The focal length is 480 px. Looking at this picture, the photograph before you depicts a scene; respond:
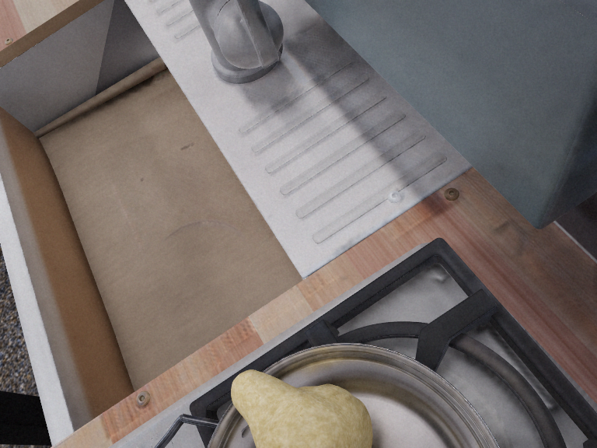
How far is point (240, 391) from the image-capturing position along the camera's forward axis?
0.150 m

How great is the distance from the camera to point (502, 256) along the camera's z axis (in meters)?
0.228

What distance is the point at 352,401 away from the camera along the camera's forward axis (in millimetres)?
153

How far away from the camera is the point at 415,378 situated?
16.0 centimetres

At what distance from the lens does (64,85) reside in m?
0.452

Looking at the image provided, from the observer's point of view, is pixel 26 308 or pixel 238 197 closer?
pixel 26 308

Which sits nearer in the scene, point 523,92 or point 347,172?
point 523,92

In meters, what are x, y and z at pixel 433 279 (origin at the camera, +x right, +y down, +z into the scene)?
(0.061, 0.025, 0.219)

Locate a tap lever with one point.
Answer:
(242, 43)

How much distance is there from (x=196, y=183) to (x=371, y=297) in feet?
0.801

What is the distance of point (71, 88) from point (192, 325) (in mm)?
267

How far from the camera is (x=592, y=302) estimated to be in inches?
8.25

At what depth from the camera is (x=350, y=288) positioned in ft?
0.765

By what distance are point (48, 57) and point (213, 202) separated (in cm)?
20.0

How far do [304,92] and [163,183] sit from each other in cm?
17.8

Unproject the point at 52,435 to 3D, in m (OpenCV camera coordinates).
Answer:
(-0.131, 0.113, 0.257)

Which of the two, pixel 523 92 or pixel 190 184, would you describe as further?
pixel 190 184

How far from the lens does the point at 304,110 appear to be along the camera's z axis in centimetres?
29.4
